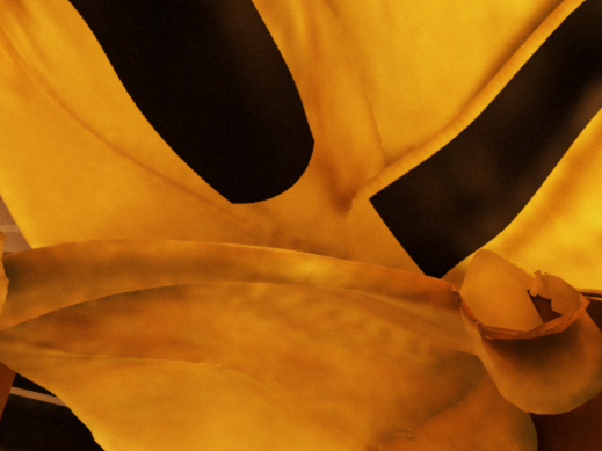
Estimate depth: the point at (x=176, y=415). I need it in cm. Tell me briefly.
Its depth is about 9.8 cm.
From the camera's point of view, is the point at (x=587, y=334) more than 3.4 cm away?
Yes
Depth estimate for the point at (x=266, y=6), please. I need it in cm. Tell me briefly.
Roughly 10.7 cm from the viewpoint.
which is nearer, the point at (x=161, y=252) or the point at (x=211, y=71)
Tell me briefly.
I'd say the point at (x=161, y=252).
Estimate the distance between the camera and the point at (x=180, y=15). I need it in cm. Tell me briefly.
Depth: 10.6 cm.
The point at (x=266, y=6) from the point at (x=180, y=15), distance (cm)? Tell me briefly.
That's roughly 1.2 cm.
